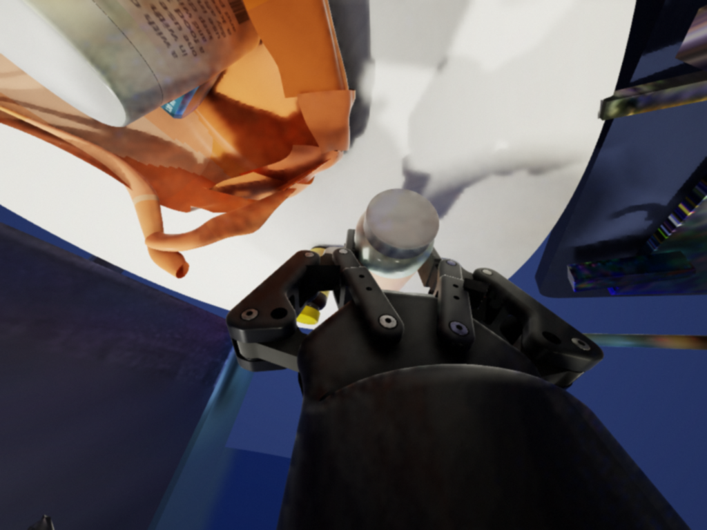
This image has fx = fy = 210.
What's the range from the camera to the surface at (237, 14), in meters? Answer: 0.12 m.
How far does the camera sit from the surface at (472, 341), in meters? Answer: 0.07 m.
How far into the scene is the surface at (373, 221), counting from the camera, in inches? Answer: 5 in.
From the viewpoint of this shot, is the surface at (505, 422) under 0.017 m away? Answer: No.
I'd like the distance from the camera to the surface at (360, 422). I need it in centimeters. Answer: 4 cm.
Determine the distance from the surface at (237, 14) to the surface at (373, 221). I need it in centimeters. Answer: 14 cm.
